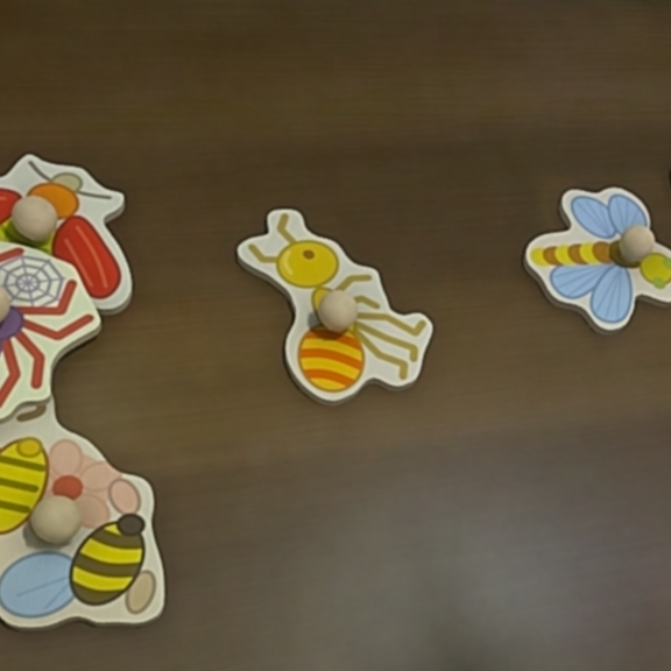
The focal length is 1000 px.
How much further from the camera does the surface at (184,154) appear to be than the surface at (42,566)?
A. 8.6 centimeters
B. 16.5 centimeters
A.

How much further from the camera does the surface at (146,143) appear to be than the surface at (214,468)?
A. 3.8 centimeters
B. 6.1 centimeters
B.

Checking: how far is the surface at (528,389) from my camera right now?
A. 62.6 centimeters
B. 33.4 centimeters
B.

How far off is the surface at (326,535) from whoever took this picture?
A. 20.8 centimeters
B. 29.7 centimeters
B.

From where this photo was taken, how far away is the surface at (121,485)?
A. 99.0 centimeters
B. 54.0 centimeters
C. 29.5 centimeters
C.

